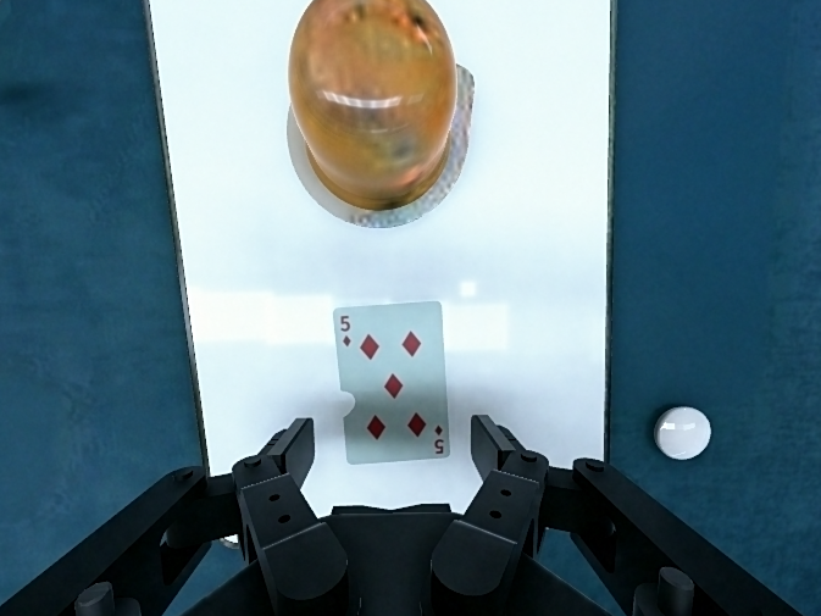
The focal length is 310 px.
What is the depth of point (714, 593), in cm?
5.6
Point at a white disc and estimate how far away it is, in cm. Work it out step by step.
Position in the image: (676, 428)
Opposite edges: (653, 433), (711, 433)
Apparent size = 711 - 653 = 58 px
Real size ≈ 3.0 cm
Depth = focal length × real size / apparent size = 310 × 3.0 / 58 = 16.0 cm
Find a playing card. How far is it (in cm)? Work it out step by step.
Position in the image: (388, 403)
Opposite edges: (387, 303), (397, 460)
Apparent size = √((397 - 387)² + (460 - 303)²) = 157 px
Real size ≈ 8.5 cm
Depth = focal length × real size / apparent size = 310 × 8.5 / 157 = 16.8 cm
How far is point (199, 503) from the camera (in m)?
0.092
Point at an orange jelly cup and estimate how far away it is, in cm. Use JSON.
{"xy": [387, 106], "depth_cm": 10.3}
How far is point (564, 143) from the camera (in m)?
0.157
